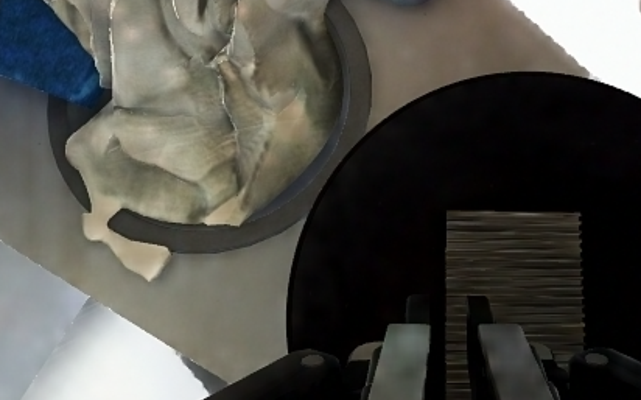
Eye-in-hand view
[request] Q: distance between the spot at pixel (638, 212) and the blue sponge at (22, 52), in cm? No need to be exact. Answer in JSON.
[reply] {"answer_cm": 30}
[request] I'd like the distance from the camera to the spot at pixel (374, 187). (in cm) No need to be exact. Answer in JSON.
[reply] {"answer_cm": 28}
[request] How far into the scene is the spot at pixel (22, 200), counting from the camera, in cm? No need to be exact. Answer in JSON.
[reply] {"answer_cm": 37}
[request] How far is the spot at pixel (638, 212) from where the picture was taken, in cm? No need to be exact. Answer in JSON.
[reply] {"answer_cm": 28}
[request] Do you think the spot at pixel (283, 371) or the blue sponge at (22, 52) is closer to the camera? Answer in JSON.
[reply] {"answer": "spot at pixel (283, 371)"}
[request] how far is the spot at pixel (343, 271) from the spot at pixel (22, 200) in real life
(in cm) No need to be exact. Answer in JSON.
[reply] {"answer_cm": 18}
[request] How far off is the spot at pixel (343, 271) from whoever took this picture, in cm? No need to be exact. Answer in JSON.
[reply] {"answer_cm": 28}
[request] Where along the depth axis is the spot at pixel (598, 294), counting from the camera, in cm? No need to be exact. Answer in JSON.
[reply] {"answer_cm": 28}
